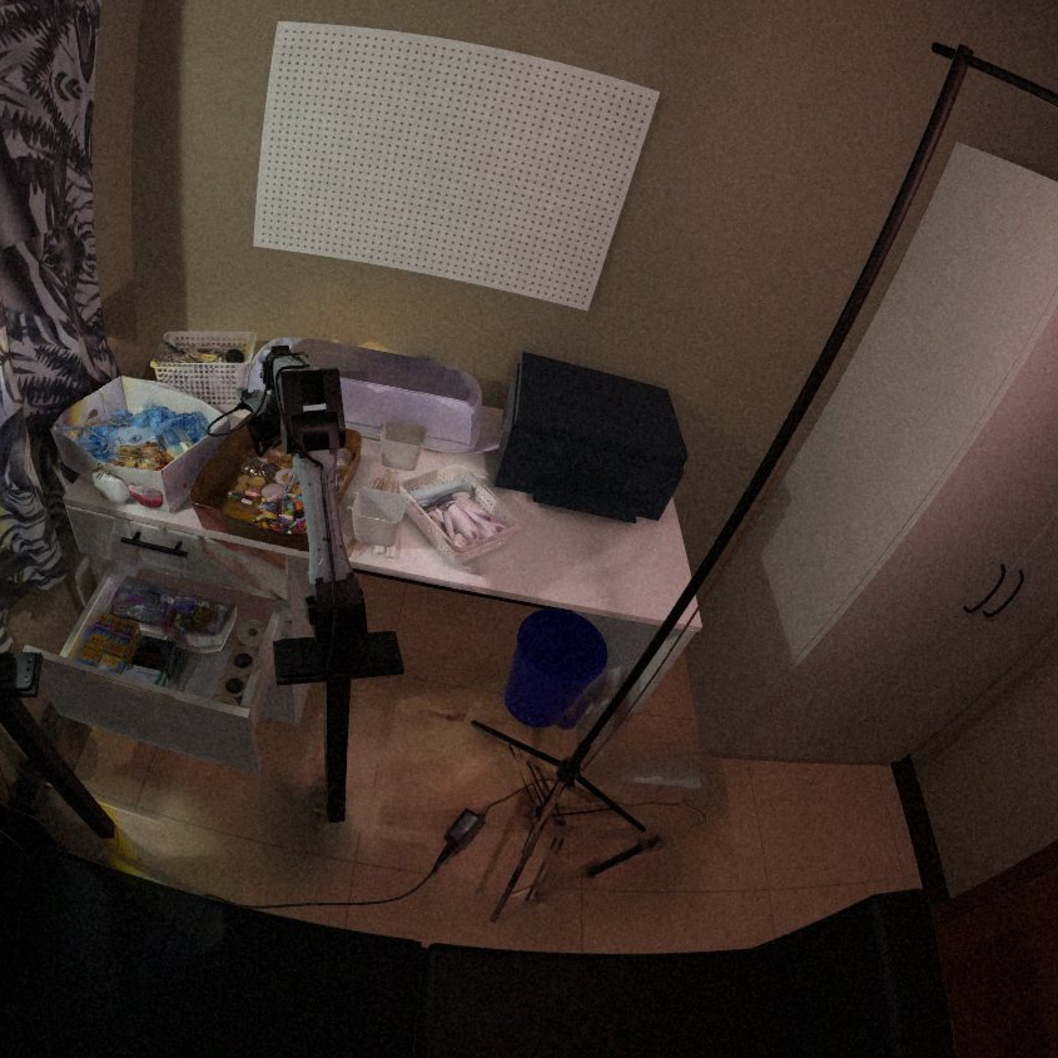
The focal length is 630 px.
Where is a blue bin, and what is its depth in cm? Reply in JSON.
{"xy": [539, 683], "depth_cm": 165.4}
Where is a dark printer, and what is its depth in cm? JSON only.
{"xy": [616, 458], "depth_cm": 134.2}
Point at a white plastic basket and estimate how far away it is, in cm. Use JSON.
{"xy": [244, 369], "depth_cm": 131.3}
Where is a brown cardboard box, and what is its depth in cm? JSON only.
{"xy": [223, 466], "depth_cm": 118.9}
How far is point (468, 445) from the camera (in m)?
1.447
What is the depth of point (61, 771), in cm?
99.9
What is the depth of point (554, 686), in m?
1.640
